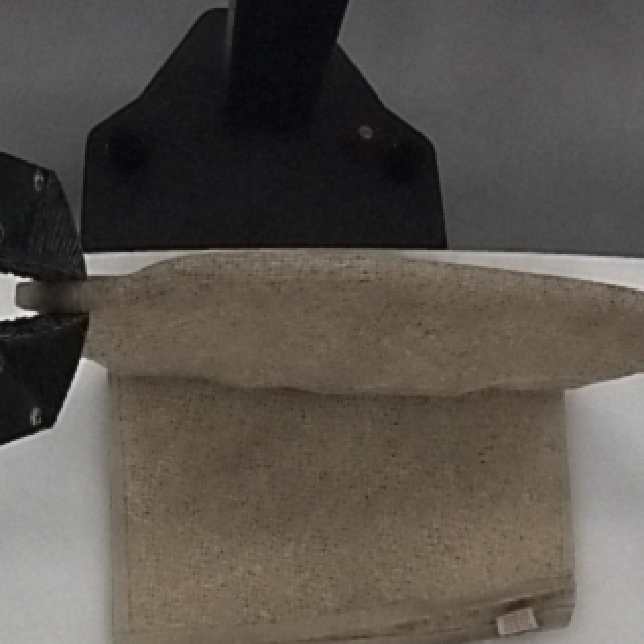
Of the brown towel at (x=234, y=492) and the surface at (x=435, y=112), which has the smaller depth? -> brown towel at (x=234, y=492)
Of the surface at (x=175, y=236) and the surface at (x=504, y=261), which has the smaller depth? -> surface at (x=504, y=261)
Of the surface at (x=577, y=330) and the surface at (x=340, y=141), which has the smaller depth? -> surface at (x=577, y=330)
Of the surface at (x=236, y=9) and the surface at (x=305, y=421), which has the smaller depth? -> surface at (x=305, y=421)
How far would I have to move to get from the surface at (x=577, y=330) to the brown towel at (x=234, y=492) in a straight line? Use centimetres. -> 23
